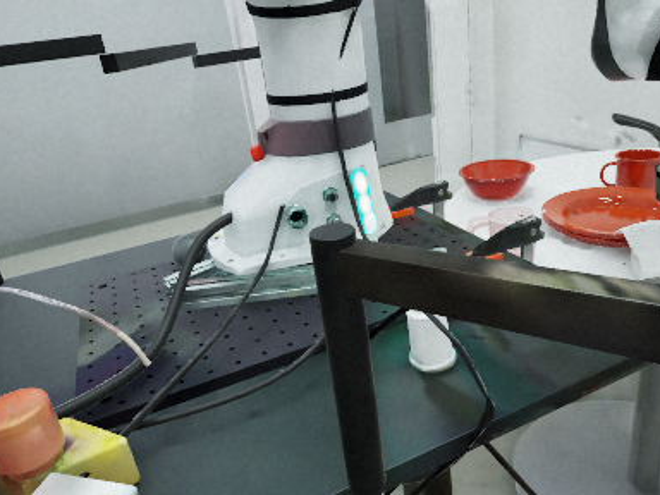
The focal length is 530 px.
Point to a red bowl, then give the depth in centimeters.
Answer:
[490,186], 111.7 centimeters

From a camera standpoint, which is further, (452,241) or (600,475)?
(600,475)

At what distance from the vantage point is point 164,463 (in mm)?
403

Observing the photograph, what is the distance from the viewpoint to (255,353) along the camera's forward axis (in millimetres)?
498

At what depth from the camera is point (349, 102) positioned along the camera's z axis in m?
0.552

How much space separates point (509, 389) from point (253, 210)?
0.991ft

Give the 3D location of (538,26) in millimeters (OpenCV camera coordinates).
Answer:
(823, -870, 2051)

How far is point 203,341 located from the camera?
530 mm

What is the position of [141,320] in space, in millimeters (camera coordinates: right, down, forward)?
(-206, 80, 587)

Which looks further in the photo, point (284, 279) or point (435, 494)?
point (435, 494)

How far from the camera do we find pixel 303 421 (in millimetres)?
422

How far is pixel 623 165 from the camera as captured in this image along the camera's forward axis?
3.477ft

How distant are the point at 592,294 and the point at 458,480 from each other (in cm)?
133.3

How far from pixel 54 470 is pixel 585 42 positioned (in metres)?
2.075

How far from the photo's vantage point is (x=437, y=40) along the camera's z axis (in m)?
2.190

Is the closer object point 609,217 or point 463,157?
point 609,217

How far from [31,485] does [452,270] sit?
0.306m

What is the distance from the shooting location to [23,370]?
55.1cm
